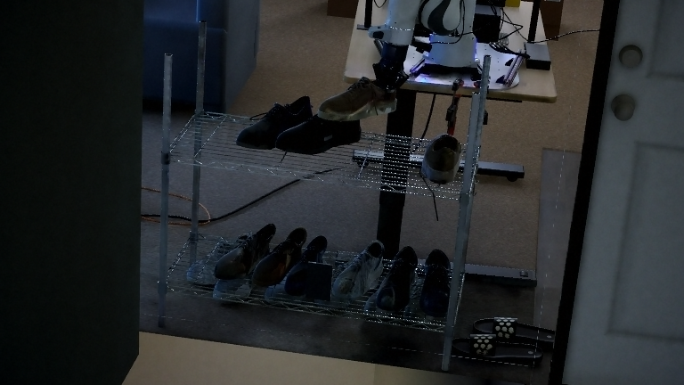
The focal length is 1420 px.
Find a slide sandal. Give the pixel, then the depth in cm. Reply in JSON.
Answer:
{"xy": [510, 352], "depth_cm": 441.4}

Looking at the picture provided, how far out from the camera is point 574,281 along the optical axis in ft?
13.281

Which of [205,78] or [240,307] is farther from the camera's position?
[205,78]

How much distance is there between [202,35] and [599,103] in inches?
51.84

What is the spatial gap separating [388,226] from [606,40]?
1.278m

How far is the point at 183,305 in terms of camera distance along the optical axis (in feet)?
15.044

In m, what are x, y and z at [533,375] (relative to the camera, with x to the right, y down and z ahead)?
(0.584, 0.559, 4.346)

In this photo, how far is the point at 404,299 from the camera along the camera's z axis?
4.345 meters

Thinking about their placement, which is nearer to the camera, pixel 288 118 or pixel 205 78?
pixel 288 118

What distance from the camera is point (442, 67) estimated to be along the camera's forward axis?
457.6 centimetres

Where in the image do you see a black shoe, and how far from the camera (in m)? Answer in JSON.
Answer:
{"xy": [282, 116], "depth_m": 4.348}

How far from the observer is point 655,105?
12.581ft

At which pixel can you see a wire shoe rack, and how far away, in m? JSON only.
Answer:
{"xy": [459, 266], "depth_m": 4.185}

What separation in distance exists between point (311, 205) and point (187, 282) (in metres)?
0.795

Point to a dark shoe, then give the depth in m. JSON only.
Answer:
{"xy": [435, 291], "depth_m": 4.328}

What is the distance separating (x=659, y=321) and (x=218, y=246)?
1511 millimetres

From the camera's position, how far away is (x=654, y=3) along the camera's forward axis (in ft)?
12.231

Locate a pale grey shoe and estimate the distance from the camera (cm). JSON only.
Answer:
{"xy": [355, 274], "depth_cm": 439.6}

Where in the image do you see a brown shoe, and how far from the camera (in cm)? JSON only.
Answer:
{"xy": [356, 102], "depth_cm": 419.6}

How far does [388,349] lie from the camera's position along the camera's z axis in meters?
4.414

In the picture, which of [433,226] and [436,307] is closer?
[436,307]

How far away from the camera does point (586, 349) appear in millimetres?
4150

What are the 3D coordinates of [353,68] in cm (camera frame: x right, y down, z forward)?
(3.6, -40.3, 461.5)
